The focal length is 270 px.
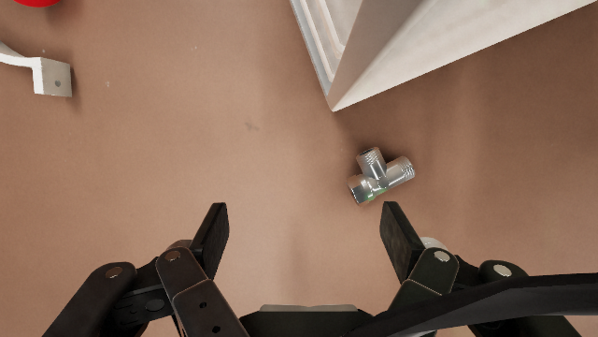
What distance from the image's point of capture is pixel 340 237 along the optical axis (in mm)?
256

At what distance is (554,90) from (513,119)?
39 mm

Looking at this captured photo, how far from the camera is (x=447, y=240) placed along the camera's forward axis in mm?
253

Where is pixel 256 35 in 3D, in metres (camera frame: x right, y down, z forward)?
(-0.036, -0.113, 0.228)

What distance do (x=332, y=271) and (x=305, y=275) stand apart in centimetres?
2.7

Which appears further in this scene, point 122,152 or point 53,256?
point 53,256

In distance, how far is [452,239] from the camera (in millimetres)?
253

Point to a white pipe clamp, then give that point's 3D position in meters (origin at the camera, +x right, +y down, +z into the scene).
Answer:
(44,76), at (-0.203, -0.073, 0.214)

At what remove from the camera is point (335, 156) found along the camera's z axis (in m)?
0.243

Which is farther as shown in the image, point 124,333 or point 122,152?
point 122,152

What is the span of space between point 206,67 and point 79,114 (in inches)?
4.93

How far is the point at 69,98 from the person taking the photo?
0.241 m

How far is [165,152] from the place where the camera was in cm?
24.7

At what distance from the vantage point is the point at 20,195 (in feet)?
0.848

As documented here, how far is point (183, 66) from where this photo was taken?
0.234 metres

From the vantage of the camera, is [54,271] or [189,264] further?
[54,271]

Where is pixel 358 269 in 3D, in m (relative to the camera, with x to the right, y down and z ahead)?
(0.058, 0.098, 0.261)

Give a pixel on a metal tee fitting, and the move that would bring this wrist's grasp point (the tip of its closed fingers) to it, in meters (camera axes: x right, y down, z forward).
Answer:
(383,180), offset (0.067, -0.011, 0.068)

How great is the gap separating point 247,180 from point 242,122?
53 mm
